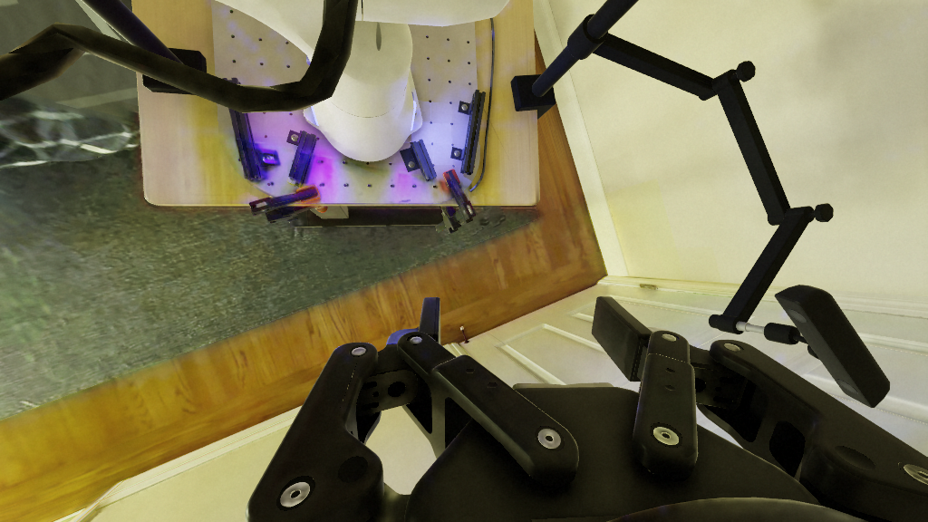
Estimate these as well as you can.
- fingertips to point (806, 325), forward component along the tool axis only? Round it. Tell me briefly.
- I'd say 15 cm.
- What lateral and vertical jog brings the TCP onto the line toward point (806, 325)? Round it. Tell me briefly.
- That's 35 cm to the right and 10 cm down.
- Right or left: which way to slide the gripper toward point (820, 321)? Tell me briefly.
- Right.
- up or down, gripper frame, gripper line to point (454, 2), how far
Round it. Tell me briefly.
- Target offset 18 cm up.
- how far is point (454, 2) off the gripper centerline, left or right? Round it. Tell me briefly.
- Something like 3 cm to the left.
